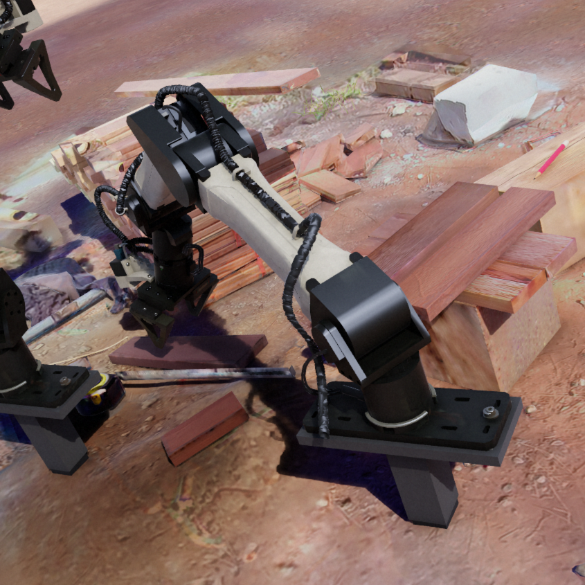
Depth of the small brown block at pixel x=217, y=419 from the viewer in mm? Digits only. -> 1073
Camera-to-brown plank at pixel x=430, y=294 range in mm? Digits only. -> 893
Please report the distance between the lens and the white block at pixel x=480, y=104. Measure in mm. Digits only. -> 1610
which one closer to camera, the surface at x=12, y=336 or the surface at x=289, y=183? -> surface at x=12, y=336
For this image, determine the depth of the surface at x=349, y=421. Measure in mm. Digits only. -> 806
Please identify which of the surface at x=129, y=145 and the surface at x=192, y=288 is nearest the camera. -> surface at x=192, y=288
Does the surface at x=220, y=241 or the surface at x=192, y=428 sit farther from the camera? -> surface at x=220, y=241
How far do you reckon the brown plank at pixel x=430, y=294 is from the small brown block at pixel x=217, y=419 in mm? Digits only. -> 347
